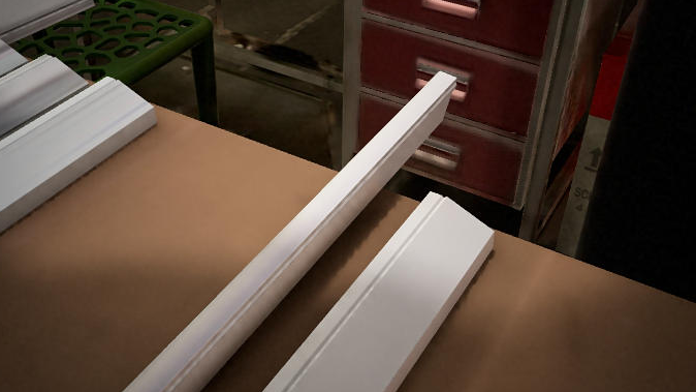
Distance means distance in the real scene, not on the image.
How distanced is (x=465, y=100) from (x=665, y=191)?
66.9 centimetres

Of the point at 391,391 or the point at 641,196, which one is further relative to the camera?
the point at 641,196

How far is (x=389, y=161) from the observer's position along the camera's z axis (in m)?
0.36

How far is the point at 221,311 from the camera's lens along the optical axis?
268mm

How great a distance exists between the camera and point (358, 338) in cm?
27.5

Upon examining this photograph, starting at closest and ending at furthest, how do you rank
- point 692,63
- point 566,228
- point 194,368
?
point 194,368 < point 692,63 < point 566,228

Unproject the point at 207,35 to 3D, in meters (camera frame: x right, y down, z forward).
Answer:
(-0.215, -0.244, 1.195)

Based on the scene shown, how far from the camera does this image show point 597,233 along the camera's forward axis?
2.181 ft

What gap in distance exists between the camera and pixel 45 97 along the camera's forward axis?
0.41 meters

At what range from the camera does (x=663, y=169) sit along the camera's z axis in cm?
58.2

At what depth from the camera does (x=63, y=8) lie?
1.641 feet

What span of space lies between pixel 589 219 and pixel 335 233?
0.41m

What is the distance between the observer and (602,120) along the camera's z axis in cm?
124.7

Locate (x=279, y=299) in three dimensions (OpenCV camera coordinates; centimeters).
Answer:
(-2.7, 4.1, 30.7)

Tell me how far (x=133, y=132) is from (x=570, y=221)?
1108mm

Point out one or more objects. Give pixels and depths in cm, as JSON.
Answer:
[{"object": "green plastic chair", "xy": [43, 38], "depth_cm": 115.4}, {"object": "drawer", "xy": [479, 154], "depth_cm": 128.3}]

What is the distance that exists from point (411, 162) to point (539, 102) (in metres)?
0.27

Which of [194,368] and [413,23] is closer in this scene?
[194,368]
